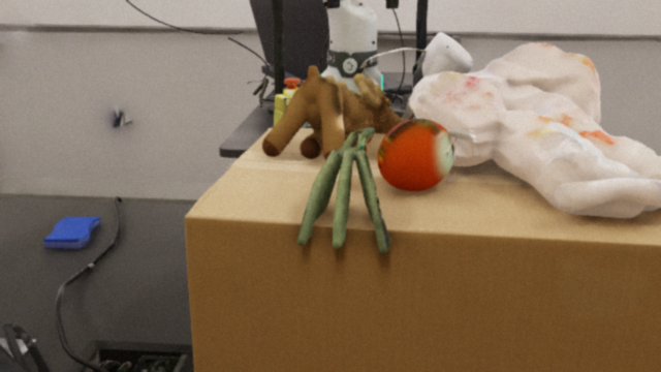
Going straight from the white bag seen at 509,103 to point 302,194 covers 11 inches.
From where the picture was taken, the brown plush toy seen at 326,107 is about 29 inches away.
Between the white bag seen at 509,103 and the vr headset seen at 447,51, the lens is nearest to the white bag.
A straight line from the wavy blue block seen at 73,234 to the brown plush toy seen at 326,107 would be 25 inches long.
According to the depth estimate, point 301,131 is 34 inches from the camera.
